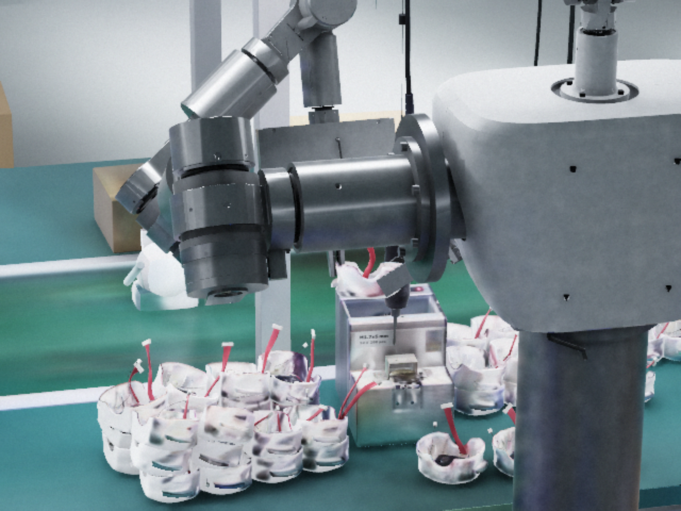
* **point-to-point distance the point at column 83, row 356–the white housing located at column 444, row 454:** 2 feet.
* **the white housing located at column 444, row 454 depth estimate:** 11 feet.
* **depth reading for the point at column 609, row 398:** 9 feet.
